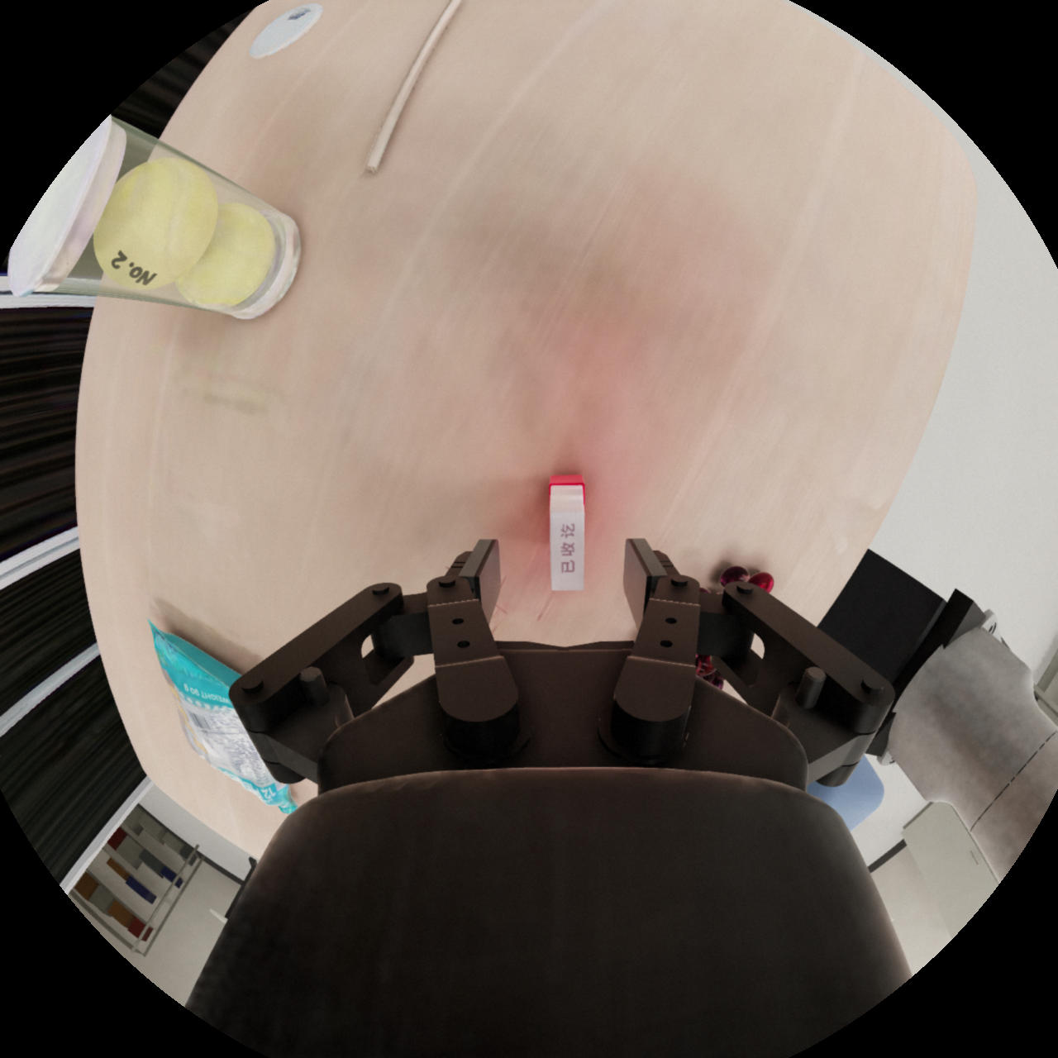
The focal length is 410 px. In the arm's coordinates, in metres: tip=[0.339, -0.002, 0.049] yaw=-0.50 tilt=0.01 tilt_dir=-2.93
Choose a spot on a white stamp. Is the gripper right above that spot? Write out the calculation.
White stamp: pixel (567, 572)
Going straight down, the gripper lands at: (562, 558)
Gap right in the image ~ 0.002 m
Gap up in the image ~ -0.007 m
Image right, in the arm's axes = (cos(yaw), sin(yaw)) = (cos(-0.50), sin(-0.50)) = (0.878, -0.479)
Image up, in the arm's axes = (-sin(yaw), cos(yaw)) = (0.479, 0.878)
Move = gap right * image right + gap up * image up = 0.002 * (0.878, -0.479) + (-0.007) * (0.479, 0.878) = (-0.002, -0.007) m
Goal = tip + move = (0.339, -0.002) + (-0.002, -0.007) = (0.337, -0.009) m
Distance to move = sqrt((-0.002)**2 + (-0.007)**2) = 0.007 m
Lined up (within 0.02 m)? 0.007 < 0.02, so yes
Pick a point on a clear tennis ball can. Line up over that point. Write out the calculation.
Clear tennis ball can: pixel (246, 241)
Going straight down, the gripper lands at: (562, 558)
Gap right in the image ~ -0.149 m
Gap up in the image ~ 0.159 m
Image right, in the arm's axes = (cos(yaw), sin(yaw)) = (cos(-0.50), sin(-0.50)) = (0.878, -0.479)
Image up, in the arm's axes = (-sin(yaw), cos(yaw)) = (0.479, 0.878)
Move = gap right * image right + gap up * image up = -0.149 * (0.878, -0.479) + 0.159 * (0.479, 0.878) = (-0.055, 0.211) m
Goal = tip + move = (0.339, -0.002) + (-0.055, 0.211) = (0.284, 0.209) m
Distance to move = sqrt((-0.055)**2 + 0.211**2) = 0.218 m
Lined up before the move (within 0.02 m)? 0.218 >= 0.02, so no
